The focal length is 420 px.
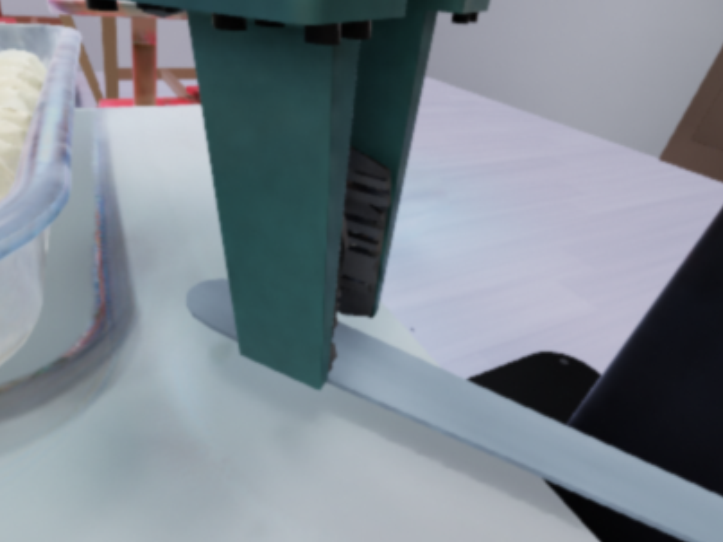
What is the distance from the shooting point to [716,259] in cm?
26.3

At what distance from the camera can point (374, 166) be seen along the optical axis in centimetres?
10.2

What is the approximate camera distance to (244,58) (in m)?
0.063

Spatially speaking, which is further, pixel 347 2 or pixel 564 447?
pixel 564 447

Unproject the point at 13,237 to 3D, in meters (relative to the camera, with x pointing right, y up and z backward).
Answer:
(-0.075, 0.006, -0.085)

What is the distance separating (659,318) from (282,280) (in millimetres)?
300

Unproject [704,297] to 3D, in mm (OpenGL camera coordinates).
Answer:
(205, -21, -270)

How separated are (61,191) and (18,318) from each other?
0.039 metres

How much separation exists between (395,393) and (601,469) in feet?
0.160

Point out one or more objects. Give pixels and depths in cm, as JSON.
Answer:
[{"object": "grey filling spatula", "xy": [517, 429], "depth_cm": 10.1}]

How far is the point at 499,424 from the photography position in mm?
101

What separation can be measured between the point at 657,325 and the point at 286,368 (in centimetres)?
29.0

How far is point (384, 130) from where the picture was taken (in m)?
0.099

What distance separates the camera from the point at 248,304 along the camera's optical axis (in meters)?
0.093

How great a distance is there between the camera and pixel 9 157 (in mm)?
172

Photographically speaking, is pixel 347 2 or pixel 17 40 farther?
pixel 17 40

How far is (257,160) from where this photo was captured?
7.2 cm
